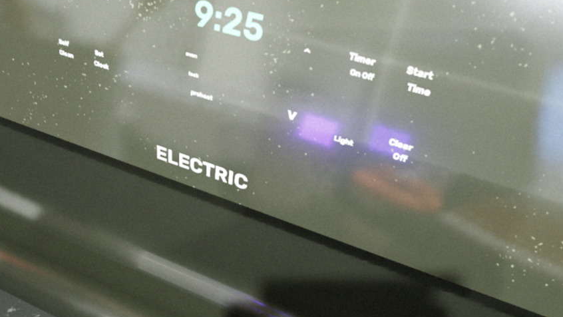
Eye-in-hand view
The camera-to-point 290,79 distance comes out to 7.5 inches.
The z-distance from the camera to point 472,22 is 6.2 inches.
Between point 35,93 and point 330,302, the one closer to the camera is point 35,93.
